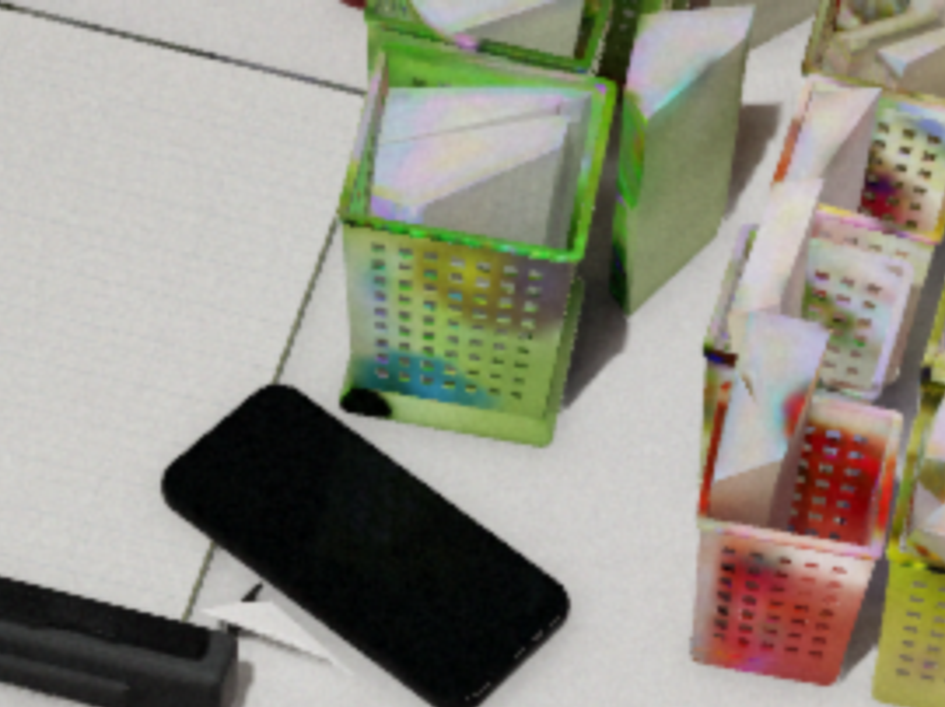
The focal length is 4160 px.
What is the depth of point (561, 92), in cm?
165.9
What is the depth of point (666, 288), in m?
1.76
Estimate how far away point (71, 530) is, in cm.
164.7
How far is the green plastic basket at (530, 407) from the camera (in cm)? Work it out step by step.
Actual size ≈ 15.4 cm
Edges: (430, 426), (493, 60)
Size in pixels = √((493 - 430)² + (426 - 60)²) = 371 px
Depth = focal length · actual size / size in pixels = 4160 · 15.4 / 371 = 172.7 cm
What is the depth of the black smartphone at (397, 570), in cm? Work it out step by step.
Actual size ≈ 16.4 cm
Edges: (210, 429), (522, 664)
Size in pixels = √((522 - 210)² + (664 - 429)²) = 391 px
Depth = focal length · actual size / size in pixels = 4160 · 16.4 / 391 = 174.5 cm
